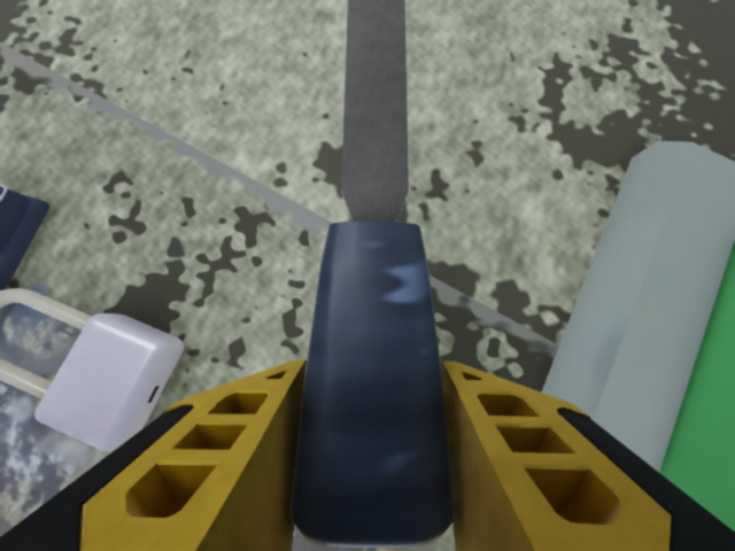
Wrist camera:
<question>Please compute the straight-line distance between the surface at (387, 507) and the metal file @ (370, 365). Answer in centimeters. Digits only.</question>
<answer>3.2</answer>
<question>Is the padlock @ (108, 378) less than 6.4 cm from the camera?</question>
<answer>Nope.</answer>
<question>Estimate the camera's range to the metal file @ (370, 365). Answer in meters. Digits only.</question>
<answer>0.072</answer>
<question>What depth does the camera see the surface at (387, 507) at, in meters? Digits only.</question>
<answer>0.066</answer>
